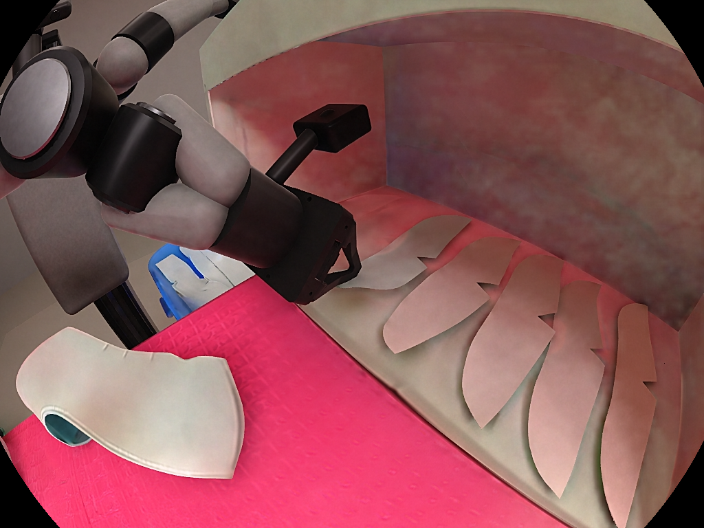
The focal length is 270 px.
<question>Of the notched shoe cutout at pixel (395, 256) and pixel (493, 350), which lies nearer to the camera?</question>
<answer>pixel (493, 350)</answer>
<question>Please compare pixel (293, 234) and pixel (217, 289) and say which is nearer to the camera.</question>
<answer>pixel (293, 234)</answer>
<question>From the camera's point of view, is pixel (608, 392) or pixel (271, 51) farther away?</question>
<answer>pixel (608, 392)</answer>
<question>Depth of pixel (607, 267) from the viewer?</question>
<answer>23.7 centimetres</answer>
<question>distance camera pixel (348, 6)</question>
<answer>6.9 centimetres</answer>
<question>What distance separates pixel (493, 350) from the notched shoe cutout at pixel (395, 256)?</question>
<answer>15.1 centimetres</answer>
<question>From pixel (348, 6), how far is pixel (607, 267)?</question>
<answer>38.0 centimetres</answer>
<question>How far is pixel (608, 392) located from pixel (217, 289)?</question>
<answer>81.3 centimetres</answer>
